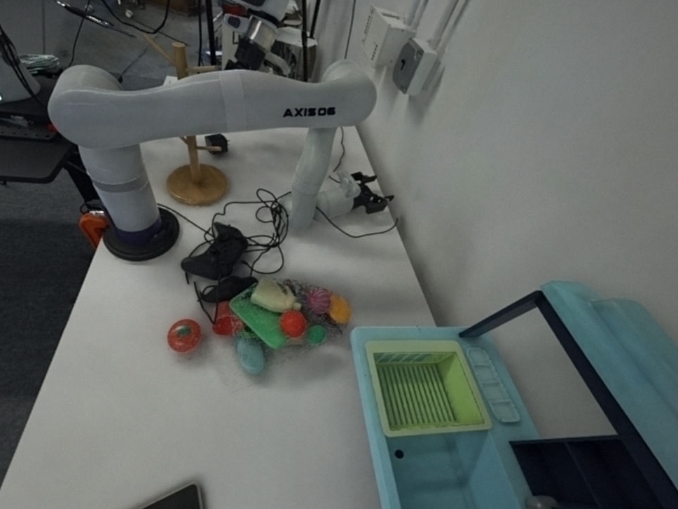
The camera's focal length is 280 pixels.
Prompt: Guess how far the red toy tomato seen at (188, 322) is from the lens. (in millimeters)
Response: 476 millimetres

Prompt: Straight-line distance, the spot at pixel (108, 275) to the wooden holder seen at (193, 181) in millimeters?
Response: 314 millimetres

Prompt: Between the wooden holder seen at (193, 181) and the toy dish rack seen at (461, 409), which is nearer the lens?
Response: the toy dish rack

Prompt: what is distance of the spot at pixel (344, 452) to the camera
(in millimeters)
Response: 500 millimetres

Prompt: depth of the spot at pixel (354, 450)
(in millimeters)
Response: 507 millimetres

Prompt: The red toy tomato seen at (188, 322) and the toy dish rack seen at (461, 409): distance in millimeters?
Response: 499 millimetres

Prompt: Along the viewing direction, how far away is the spot at pixel (108, 275) in millimeters?
Response: 516 millimetres

Prompt: distance from camera to the spot at pixel (502, 448) in millimeters?
Response: 483 millimetres

